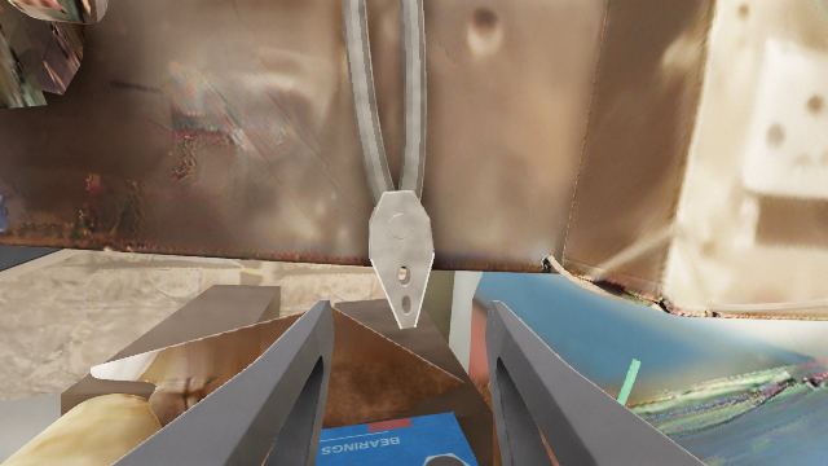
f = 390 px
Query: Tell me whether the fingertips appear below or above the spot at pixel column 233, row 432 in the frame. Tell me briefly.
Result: The fingertips appear above the spot at pixel column 233, row 432 in the frame.
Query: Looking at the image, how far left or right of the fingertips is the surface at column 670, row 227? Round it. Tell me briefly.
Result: Roughly 0.08m right.
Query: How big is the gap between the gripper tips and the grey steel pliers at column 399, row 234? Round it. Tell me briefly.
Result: That's about 0.05m.
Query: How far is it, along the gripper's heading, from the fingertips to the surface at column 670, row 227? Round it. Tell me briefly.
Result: Around 0.02m forward.
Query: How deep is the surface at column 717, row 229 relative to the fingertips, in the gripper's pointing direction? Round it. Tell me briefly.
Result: 0.02m more.
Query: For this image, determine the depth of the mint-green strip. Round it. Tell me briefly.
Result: Looks like 0.16m.
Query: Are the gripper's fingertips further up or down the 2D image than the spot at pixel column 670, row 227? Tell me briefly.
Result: The gripper's fingertips are further down in the 2D image.
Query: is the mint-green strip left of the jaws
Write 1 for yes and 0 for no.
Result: 0
